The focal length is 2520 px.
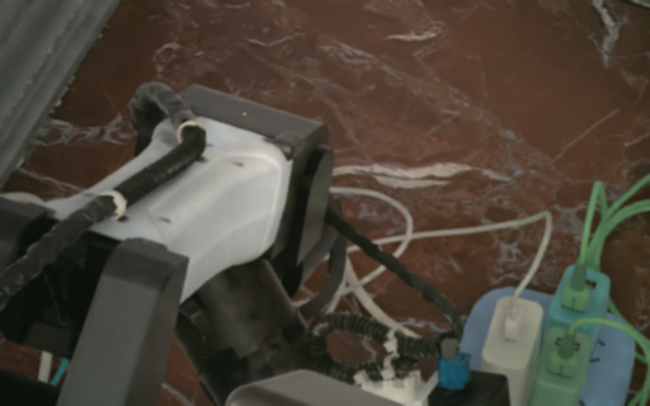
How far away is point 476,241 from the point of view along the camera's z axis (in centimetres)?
150.8

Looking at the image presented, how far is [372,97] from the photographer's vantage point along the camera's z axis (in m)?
1.57

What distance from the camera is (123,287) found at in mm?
962

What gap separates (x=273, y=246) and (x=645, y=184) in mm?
430

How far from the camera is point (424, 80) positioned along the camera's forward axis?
5.191 ft

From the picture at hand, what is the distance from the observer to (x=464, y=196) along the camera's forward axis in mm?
1528

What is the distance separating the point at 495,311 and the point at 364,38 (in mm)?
292

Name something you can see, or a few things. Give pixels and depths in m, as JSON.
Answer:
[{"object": "green cables", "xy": [594, 256], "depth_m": 1.443}, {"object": "green plug", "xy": [568, 367], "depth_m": 1.348}, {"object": "white usb cable", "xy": [409, 221], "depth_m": 1.455}]

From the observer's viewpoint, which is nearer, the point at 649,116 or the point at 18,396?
the point at 18,396

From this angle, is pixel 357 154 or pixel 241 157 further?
pixel 357 154

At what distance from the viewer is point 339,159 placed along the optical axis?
154.5 centimetres

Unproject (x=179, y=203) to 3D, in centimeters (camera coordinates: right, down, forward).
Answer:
(-6.0, 0.0, 104.8)

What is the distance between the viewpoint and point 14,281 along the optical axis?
0.95 metres

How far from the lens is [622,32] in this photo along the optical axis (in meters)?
1.60

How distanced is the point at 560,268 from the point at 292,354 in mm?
324

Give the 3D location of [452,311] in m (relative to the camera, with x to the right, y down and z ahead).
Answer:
(0.061, 0.052, 1.197)

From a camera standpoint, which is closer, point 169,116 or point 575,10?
point 169,116

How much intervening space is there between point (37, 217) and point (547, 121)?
0.63 metres
